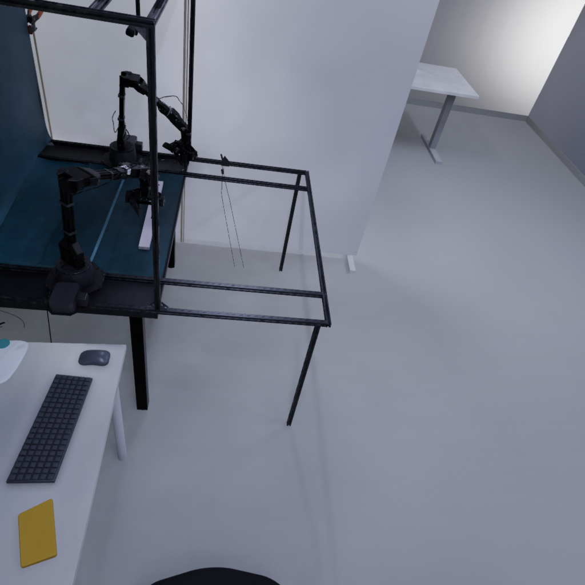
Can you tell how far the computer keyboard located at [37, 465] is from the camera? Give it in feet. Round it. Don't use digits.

Five feet.

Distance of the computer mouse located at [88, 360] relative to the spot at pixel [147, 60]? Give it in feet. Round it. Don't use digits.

Three feet.

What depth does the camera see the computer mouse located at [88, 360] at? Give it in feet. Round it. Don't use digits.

Five feet.

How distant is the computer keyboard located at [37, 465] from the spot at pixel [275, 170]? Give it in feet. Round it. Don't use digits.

Six feet.

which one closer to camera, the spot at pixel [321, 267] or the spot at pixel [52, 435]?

The spot at pixel [52, 435].

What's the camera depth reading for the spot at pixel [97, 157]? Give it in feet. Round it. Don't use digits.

Nine feet.

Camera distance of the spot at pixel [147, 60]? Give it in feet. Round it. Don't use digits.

Four feet.

